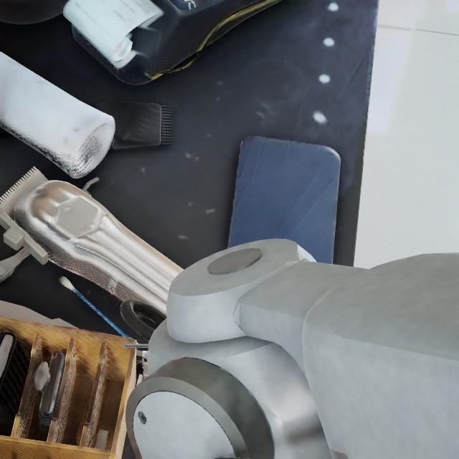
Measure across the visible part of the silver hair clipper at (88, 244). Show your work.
Actual span ≈ 5.1 cm
Endpoints: (75, 273), (105, 208)
Apparent span = √((105 − 75)² + (273 − 208)²) = 72 px
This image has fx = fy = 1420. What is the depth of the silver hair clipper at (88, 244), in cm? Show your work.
Depth = focal length × actual span / apparent span = 1420 × 5.1 / 72 = 100.6 cm
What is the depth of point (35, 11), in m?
1.109
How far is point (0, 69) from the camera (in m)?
1.067
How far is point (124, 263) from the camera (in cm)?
98.6
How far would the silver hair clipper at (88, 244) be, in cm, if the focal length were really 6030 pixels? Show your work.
Depth = focal length × actual span / apparent span = 6030 × 5.1 / 72 = 427.1 cm
